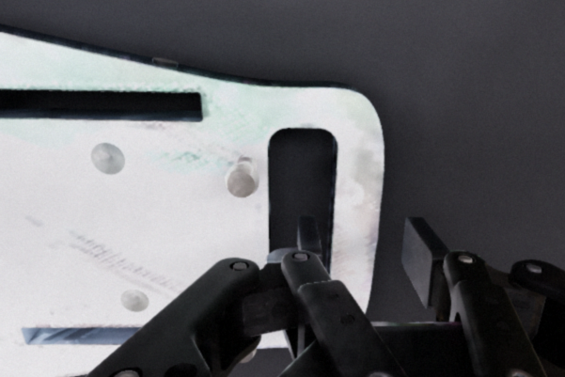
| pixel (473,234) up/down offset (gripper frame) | down: 12 mm |
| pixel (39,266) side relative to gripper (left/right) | left |
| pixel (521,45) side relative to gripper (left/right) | right |
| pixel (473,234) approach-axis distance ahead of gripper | 1 inch |
